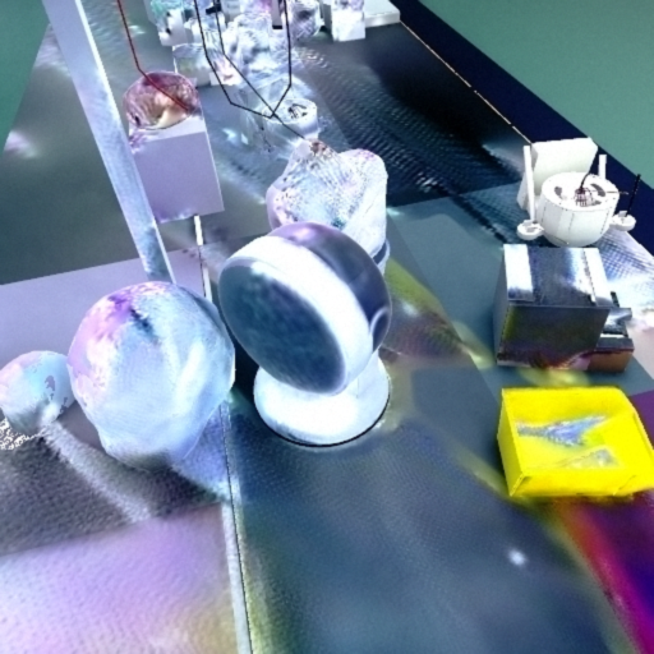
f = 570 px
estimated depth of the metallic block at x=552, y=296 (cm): 74.3
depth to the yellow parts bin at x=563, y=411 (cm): 70.8
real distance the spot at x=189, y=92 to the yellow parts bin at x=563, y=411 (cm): 83.5
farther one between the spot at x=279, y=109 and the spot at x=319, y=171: spot at x=279, y=109
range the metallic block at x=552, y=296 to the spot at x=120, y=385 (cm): 54.8
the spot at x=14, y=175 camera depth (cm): 133.6
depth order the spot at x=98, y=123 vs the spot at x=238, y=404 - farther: spot at x=238, y=404
